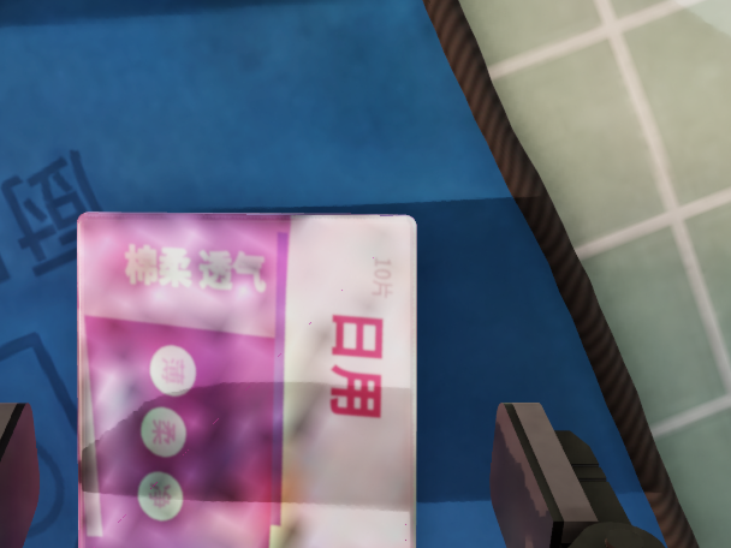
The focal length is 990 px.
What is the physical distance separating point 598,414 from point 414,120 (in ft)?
0.268

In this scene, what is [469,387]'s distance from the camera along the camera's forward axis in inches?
9.24

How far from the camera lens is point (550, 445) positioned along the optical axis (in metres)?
0.167

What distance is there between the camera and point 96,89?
0.222 meters

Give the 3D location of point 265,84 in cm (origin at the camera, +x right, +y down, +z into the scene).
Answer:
(-2.3, -4.3, 22.5)

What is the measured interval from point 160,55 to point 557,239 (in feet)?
0.327

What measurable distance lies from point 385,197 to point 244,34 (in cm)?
4.9

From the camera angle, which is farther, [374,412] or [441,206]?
[441,206]

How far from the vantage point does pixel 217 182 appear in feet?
0.743

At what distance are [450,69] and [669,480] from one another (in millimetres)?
110

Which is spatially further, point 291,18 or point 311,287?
point 291,18

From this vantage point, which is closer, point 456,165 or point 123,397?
point 123,397

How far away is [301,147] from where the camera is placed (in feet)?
0.746

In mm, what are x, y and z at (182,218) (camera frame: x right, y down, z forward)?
(-35, -11, 185)

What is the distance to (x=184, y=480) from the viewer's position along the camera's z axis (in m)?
0.187

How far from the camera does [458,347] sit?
0.234 metres

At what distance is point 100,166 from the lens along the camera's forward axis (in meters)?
0.223

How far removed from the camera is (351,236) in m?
0.189

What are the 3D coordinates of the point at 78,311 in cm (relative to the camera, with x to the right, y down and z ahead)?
(-5.4, 0.7, 18.3)

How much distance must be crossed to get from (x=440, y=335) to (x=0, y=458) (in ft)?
0.364

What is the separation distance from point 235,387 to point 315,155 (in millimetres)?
65
